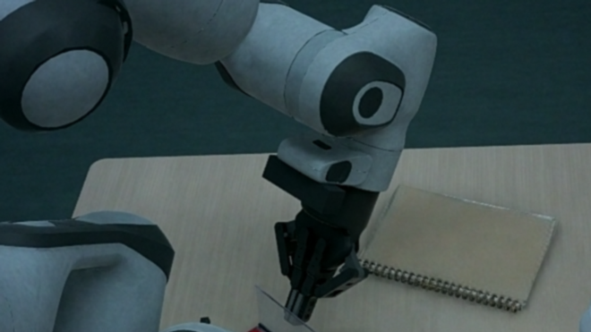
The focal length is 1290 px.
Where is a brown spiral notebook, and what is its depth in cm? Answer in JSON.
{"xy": [495, 263], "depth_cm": 149.7}
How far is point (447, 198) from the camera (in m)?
1.57
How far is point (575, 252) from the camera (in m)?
1.51
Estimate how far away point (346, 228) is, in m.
1.34
